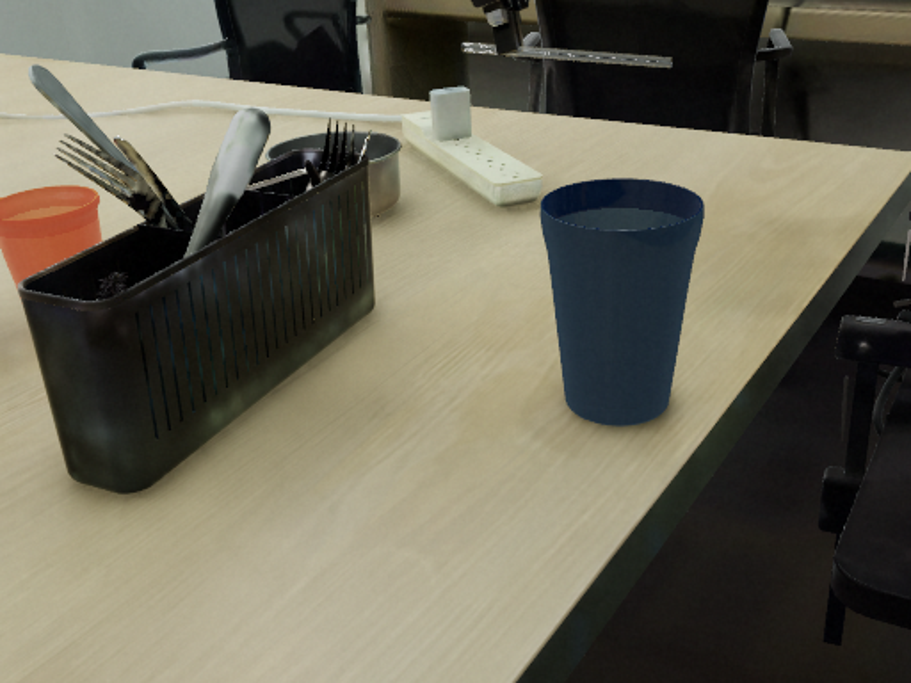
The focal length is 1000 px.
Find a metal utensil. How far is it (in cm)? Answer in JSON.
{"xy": [239, 134], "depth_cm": 53.9}
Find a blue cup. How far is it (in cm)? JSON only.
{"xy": [605, 278], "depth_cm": 50.6}
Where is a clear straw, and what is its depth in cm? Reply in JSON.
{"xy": [584, 56], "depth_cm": 92.1}
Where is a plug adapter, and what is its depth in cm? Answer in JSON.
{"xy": [447, 112], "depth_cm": 99.9}
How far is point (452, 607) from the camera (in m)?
0.43
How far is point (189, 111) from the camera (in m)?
1.29
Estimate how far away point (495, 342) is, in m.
0.66
